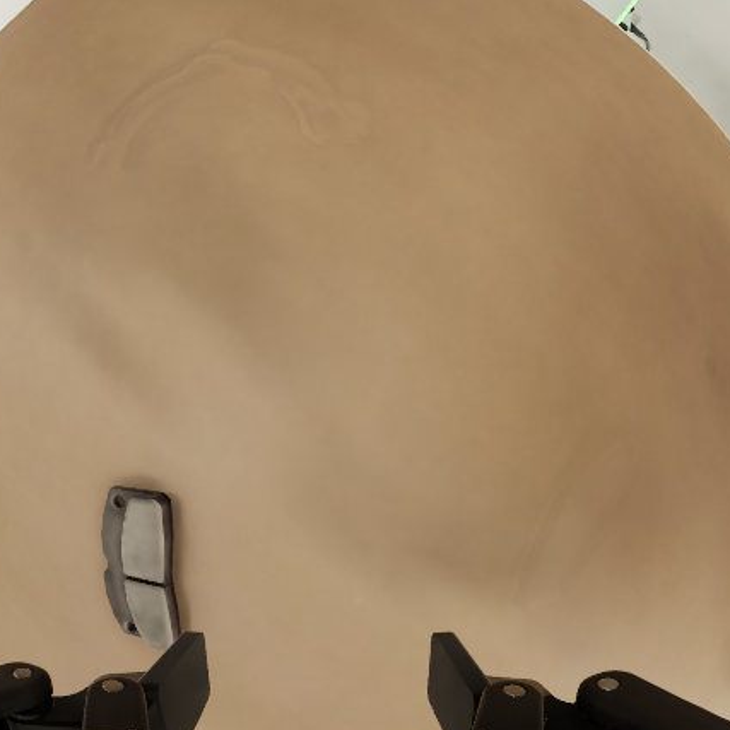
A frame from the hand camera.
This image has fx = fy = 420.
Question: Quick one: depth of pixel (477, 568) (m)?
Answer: 0.194

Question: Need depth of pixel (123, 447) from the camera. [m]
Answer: 0.183

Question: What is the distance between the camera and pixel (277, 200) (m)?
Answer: 0.195

